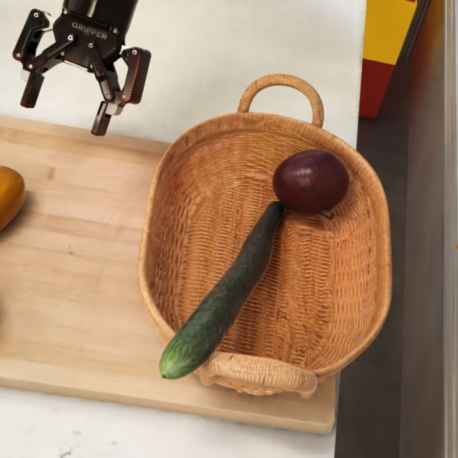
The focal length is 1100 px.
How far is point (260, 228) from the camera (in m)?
1.226
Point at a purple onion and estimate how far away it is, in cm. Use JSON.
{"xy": [318, 176], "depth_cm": 123.0}
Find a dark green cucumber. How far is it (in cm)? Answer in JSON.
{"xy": [242, 278], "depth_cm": 113.3}
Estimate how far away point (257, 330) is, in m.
1.181
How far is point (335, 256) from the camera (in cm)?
126.3
